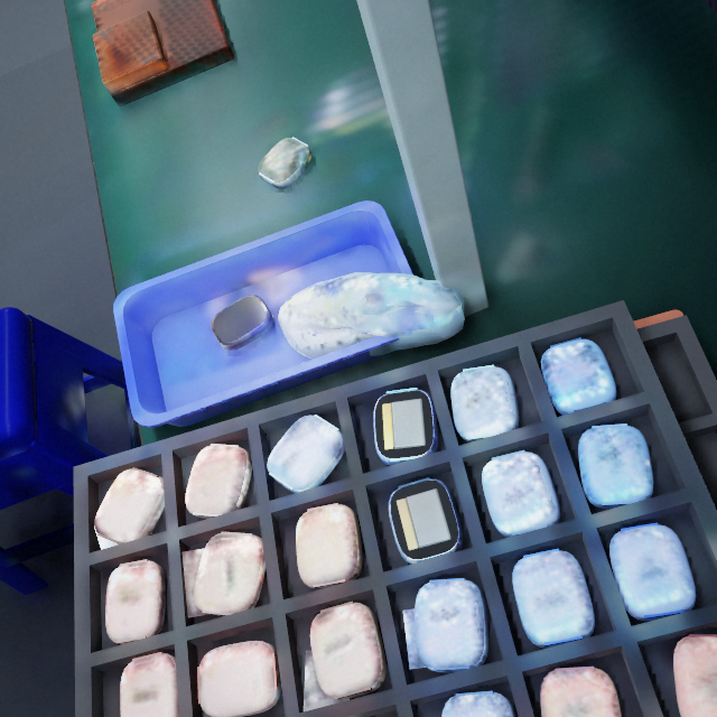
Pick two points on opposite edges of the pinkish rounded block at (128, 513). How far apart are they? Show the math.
Real span ≈ 5.5 cm
Edge pixels: (115, 542), (149, 472)
Apparent span = √((149 - 115)² + (542 - 472)²) = 78 px
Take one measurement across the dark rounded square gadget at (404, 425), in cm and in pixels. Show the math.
Real span ≈ 4.5 cm
Edge pixels: (374, 430), (436, 421)
Apparent span = √((436 - 374)² + (430 - 421)²) = 63 px
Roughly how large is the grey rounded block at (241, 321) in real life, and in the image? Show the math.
Real span ≈ 5.6 cm
Edge pixels: (216, 338), (267, 306)
Apparent span = √((267 - 216)² + (338 - 306)²) = 60 px
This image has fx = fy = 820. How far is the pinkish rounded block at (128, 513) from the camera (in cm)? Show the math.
Depth = focal length × real span / apparent span = 820 × 5.5 / 78 = 57.8 cm
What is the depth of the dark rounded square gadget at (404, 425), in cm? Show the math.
Depth = focal length × real span / apparent span = 820 × 4.5 / 63 = 58.6 cm
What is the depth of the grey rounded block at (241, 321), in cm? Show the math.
Depth = focal length × real span / apparent span = 820 × 5.6 / 60 = 76.5 cm
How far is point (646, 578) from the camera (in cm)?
49.4
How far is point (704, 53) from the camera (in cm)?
80.8
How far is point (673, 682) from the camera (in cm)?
47.9
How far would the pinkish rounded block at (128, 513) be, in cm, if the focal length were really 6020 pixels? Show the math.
Depth = focal length × real span / apparent span = 6020 × 5.5 / 78 = 424.5 cm
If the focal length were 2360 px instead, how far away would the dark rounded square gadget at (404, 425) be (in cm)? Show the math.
Depth = focal length × real span / apparent span = 2360 × 4.5 / 63 = 168.6 cm
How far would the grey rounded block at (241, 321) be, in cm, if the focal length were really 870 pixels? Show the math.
Depth = focal length × real span / apparent span = 870 × 5.6 / 60 = 81.2 cm
